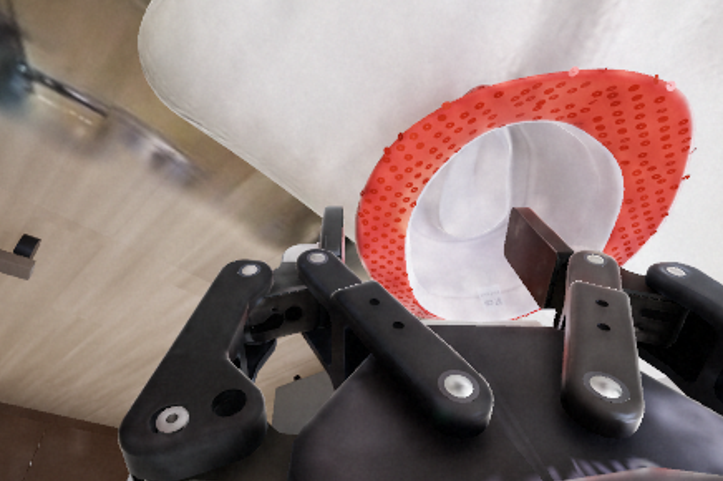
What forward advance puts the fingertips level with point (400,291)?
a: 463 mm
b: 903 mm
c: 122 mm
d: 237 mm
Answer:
c
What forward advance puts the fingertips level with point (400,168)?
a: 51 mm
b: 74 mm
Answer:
b
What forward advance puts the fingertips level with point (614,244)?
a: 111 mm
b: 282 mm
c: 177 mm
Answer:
a
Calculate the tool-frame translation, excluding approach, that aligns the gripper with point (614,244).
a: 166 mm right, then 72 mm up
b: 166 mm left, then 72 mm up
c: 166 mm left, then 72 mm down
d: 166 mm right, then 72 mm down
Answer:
d
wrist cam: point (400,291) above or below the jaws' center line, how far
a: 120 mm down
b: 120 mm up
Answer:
a
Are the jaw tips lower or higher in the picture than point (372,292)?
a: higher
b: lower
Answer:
a
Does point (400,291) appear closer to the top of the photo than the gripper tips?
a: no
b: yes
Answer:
a
